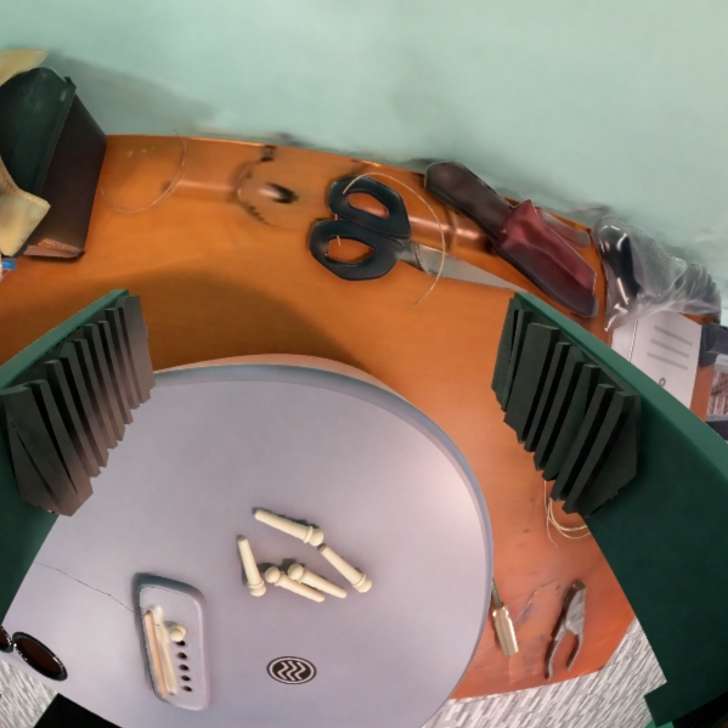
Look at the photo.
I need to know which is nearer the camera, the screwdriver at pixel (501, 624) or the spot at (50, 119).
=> The spot at (50, 119)
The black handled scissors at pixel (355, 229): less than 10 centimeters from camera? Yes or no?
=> No
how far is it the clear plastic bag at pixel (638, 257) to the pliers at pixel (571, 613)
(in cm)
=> Approx. 30.7 centimeters
